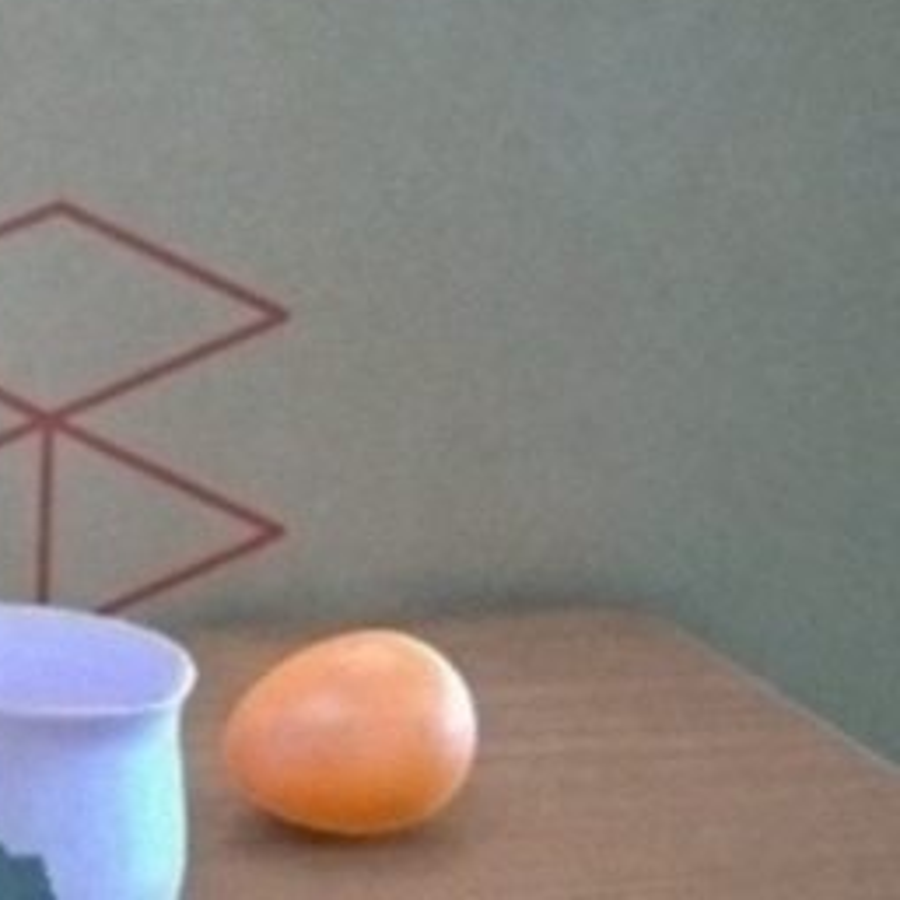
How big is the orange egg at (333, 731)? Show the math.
Real size ≈ 3.9 cm
Endpoints: (225, 731), (476, 731)
Apparent size = 476 − 225 = 251 px
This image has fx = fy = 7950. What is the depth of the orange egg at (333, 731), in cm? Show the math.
Distance from the camera = focal length × real size ÷ apparent size = 7950 × 3.9 ÷ 251 = 123.5 cm
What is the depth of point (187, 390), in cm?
135.9
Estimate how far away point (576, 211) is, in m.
1.375
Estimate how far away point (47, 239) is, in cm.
134.5
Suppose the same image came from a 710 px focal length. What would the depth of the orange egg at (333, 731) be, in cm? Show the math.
Distance from the camera = focal length × real size ÷ apparent size = 710 × 3.9 ÷ 251 = 11.0 cm
